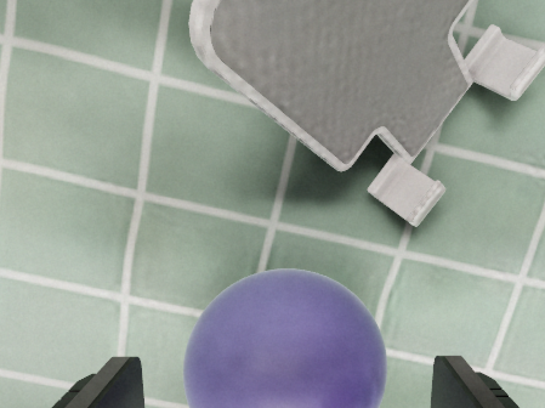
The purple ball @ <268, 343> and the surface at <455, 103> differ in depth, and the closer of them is the purple ball @ <268, 343>.
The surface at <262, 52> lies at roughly 4.5 in from the camera.
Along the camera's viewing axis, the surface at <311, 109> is 5.2 in out.
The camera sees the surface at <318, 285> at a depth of 5.6 in.
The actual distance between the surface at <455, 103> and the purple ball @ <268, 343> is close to 4.0 in.
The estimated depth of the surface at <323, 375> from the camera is 4.8 in.
